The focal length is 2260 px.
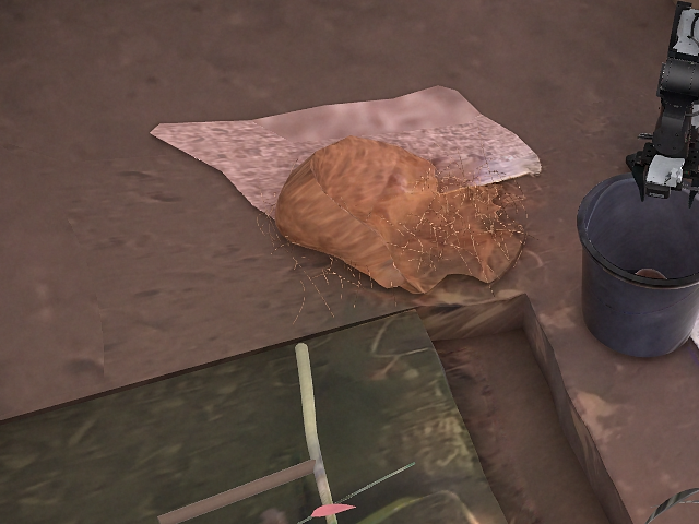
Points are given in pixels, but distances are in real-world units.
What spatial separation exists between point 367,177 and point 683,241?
24.53 inches

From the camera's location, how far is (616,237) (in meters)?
4.20

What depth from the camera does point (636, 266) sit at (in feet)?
13.98

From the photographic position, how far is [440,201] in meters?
4.38

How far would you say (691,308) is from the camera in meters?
4.04

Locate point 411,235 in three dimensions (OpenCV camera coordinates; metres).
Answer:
(0.118, -0.051, 4.318)

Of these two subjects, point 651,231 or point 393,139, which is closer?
point 651,231

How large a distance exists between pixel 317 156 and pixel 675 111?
76.1cm

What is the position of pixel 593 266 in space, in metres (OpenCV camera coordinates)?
(0.435, 0.009, 4.021)

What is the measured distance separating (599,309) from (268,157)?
774 mm

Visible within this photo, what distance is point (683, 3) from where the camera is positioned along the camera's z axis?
13.371 feet

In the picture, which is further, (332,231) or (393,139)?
(393,139)

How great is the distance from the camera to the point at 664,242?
420.3 centimetres

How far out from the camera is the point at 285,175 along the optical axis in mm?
4425

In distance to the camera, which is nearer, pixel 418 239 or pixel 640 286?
pixel 640 286

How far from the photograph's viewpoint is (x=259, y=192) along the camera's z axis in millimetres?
4390

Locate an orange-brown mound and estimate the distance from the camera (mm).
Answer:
[388, 162], 4375 mm

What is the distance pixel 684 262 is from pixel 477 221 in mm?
413
